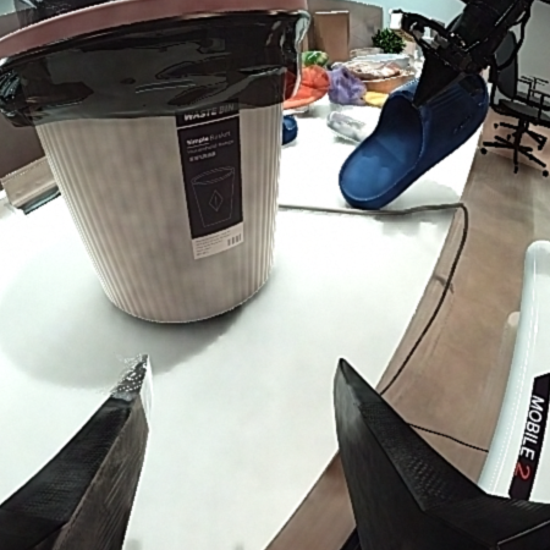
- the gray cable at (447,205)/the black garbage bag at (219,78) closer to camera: The black garbage bag.
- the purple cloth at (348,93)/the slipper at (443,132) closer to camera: The slipper.
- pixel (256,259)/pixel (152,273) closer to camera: Pixel (152,273).
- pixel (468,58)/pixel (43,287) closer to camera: Pixel (468,58).
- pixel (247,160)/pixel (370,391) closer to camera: Pixel (370,391).
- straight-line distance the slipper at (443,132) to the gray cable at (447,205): 4.4in.
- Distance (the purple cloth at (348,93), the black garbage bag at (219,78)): 33.0in.
